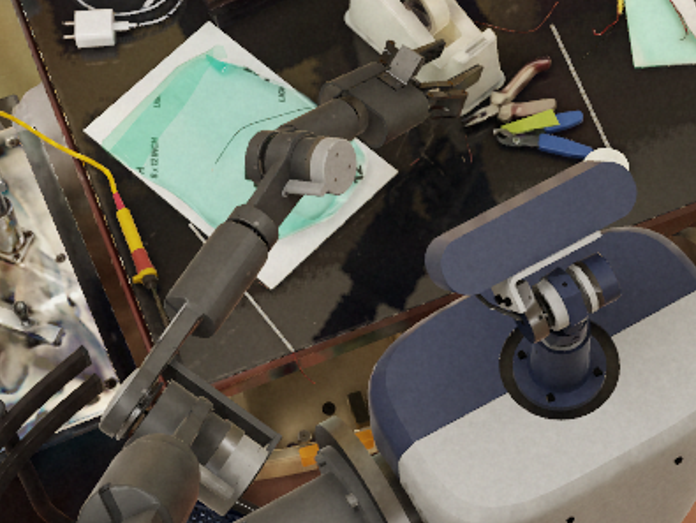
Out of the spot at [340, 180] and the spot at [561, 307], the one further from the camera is the spot at [340, 180].
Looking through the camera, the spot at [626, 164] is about 2.56 metres away.
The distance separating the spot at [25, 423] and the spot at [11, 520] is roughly 0.24 metres.
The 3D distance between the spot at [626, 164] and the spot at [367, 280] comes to 0.32 metres.
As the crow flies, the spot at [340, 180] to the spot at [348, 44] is 0.47 metres.
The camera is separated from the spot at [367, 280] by 2.53 metres.
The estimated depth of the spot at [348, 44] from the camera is 2.67 metres.
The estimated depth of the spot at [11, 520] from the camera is 2.68 metres.
